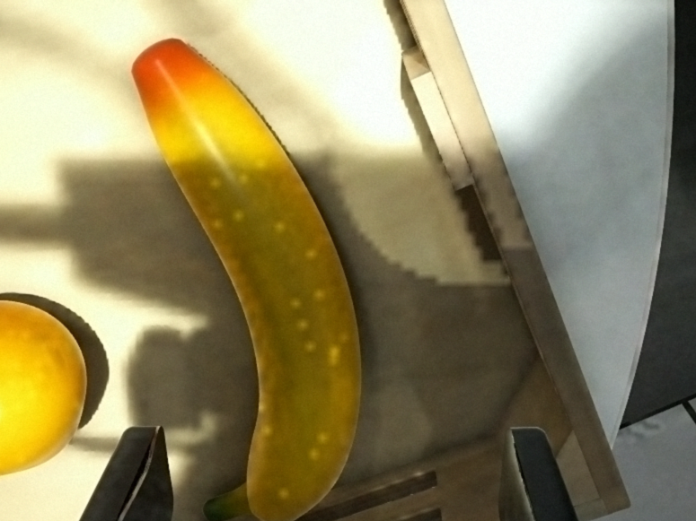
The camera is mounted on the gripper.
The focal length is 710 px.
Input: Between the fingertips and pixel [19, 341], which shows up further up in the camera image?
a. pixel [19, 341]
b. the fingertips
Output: a
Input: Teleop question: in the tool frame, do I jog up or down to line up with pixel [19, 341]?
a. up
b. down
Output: b
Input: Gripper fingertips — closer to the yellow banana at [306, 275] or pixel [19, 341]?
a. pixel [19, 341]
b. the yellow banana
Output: b
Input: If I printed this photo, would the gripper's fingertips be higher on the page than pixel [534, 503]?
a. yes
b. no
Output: a
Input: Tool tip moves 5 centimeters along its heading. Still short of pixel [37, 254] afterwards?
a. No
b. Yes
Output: b
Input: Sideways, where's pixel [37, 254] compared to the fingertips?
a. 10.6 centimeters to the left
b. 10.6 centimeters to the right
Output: a
